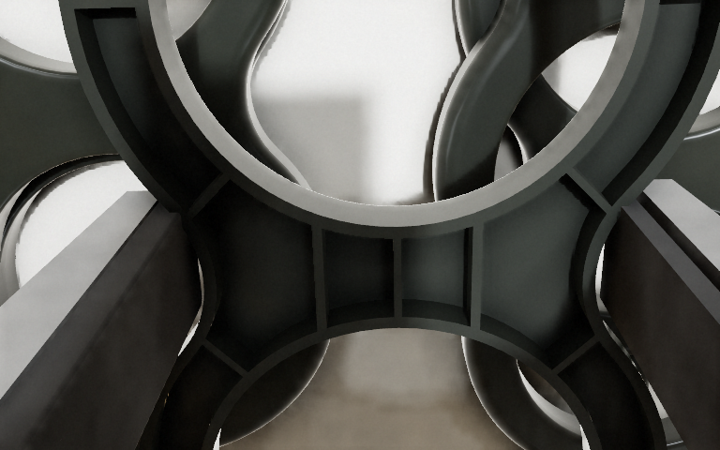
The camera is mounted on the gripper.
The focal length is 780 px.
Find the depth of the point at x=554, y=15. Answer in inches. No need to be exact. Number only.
4
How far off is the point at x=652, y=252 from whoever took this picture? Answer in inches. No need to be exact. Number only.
3
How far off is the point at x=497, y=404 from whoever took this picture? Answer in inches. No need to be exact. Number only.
5
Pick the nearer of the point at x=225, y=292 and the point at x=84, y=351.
point at x=84, y=351
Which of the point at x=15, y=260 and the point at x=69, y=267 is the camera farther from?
point at x=15, y=260
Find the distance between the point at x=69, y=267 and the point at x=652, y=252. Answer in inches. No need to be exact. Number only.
2
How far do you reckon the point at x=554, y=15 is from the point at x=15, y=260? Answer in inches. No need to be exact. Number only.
4
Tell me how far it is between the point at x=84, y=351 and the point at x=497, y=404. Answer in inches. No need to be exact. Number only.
4
